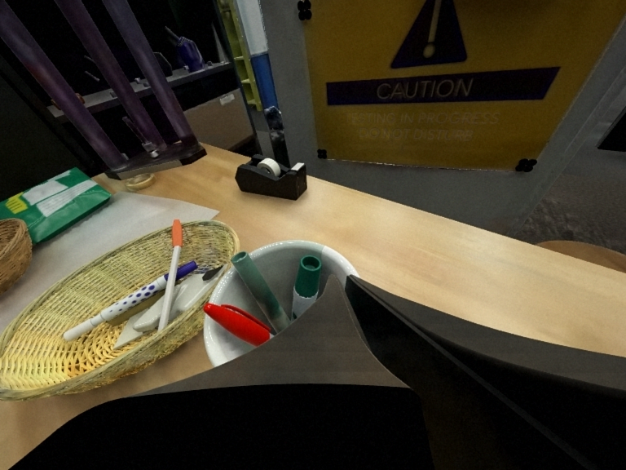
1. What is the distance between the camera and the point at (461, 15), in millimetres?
It's 657 mm away.
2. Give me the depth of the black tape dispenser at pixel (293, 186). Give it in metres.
The depth is 0.394 m.
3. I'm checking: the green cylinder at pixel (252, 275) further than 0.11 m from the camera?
yes
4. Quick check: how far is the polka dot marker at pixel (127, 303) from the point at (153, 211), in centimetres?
Approximately 25.6 cm.
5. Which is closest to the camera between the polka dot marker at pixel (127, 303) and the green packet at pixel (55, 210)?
The polka dot marker is the nearer one.
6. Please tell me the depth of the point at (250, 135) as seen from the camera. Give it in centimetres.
Maybe 153.1 cm.
